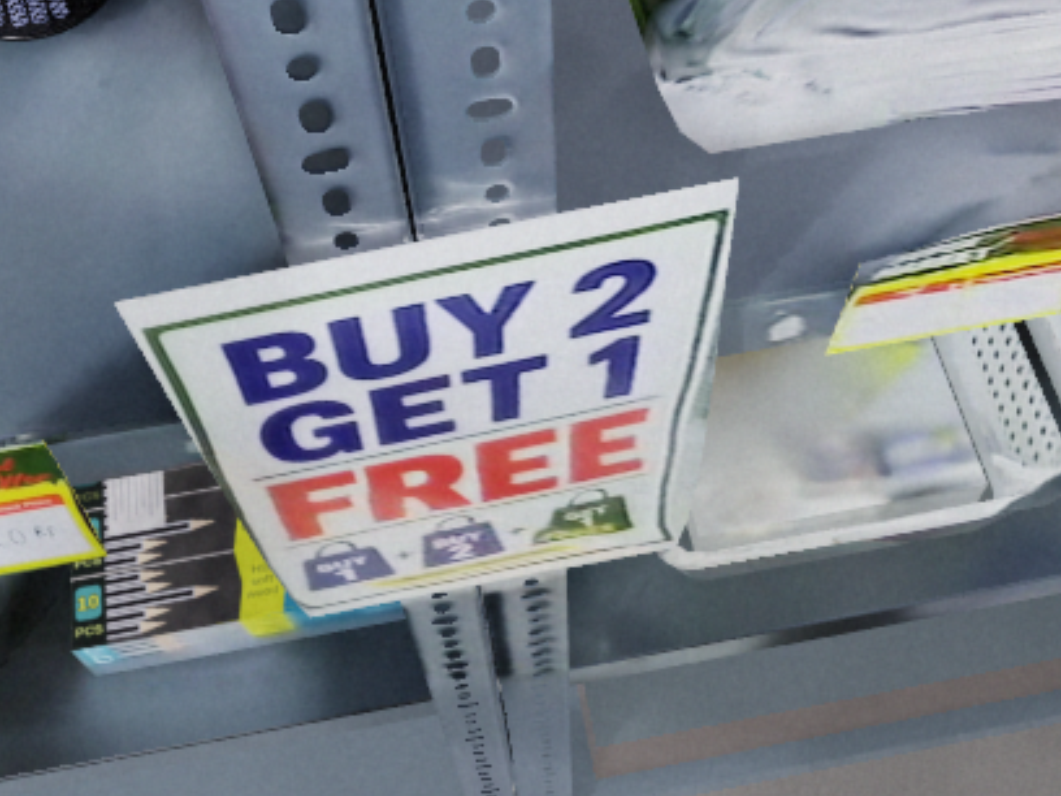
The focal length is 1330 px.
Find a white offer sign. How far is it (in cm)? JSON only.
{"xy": [357, 368], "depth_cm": 48.9}
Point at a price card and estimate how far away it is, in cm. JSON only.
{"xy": [916, 284], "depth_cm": 52.0}
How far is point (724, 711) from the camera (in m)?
1.149
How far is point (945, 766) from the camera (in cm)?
171.9
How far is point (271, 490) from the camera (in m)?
0.547
